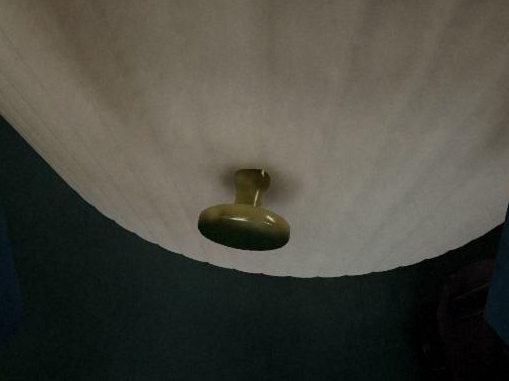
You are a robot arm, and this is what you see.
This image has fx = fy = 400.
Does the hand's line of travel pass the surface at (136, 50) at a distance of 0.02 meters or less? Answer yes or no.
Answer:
no
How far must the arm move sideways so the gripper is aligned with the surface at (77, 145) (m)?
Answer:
left: 0.056 meters
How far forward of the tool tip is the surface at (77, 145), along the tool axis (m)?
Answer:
0.064 meters
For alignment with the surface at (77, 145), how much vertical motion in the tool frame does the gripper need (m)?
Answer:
up: 0.004 meters
